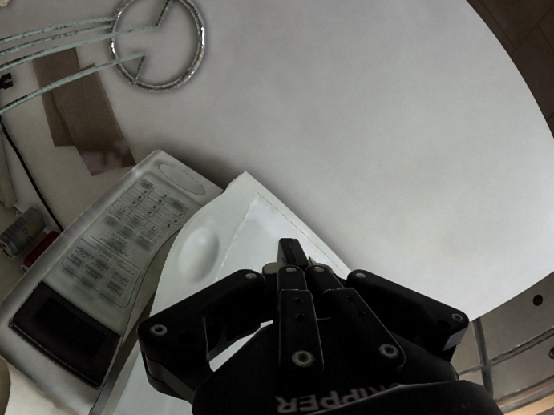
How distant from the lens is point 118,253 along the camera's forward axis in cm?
22.6

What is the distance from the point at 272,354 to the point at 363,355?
0.089 ft

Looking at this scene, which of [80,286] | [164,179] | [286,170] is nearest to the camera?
[80,286]

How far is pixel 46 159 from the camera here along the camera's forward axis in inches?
16.44

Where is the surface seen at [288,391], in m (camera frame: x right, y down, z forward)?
(0.004, 0.047, 0.066)

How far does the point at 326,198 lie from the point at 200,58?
0.22 meters

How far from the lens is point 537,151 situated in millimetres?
264

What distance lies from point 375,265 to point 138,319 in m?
0.33

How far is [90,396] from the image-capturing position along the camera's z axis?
14.0cm

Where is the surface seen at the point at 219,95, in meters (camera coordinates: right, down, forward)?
(-0.063, -0.129, 0.315)

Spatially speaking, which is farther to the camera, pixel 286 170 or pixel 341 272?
pixel 341 272

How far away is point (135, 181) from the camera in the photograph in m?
0.29

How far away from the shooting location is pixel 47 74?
12.30 inches

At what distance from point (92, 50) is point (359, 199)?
1.303ft

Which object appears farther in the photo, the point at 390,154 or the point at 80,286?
the point at 390,154

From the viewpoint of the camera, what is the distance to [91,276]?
19.8 cm

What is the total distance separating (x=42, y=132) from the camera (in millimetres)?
382
